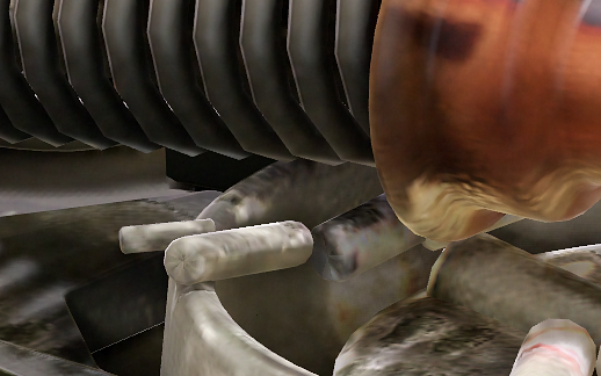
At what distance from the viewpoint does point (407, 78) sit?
47.3 cm

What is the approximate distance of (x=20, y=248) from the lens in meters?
0.546

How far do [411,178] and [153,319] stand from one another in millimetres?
83

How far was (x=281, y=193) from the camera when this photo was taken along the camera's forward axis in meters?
0.502

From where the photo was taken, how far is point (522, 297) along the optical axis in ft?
1.629

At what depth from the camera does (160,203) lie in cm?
56.1

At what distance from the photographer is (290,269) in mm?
507

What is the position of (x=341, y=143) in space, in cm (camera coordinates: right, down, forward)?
(0.5, -0.5, 48.7)

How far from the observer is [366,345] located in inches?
19.56

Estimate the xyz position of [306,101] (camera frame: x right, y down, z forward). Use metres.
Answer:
(0.001, -0.010, 0.484)

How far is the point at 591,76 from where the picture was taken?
1.540 feet

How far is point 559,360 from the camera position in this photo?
47.3cm

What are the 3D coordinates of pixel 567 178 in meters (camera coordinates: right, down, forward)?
(0.030, -0.001, 0.478)

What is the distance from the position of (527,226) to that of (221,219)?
0.051 m
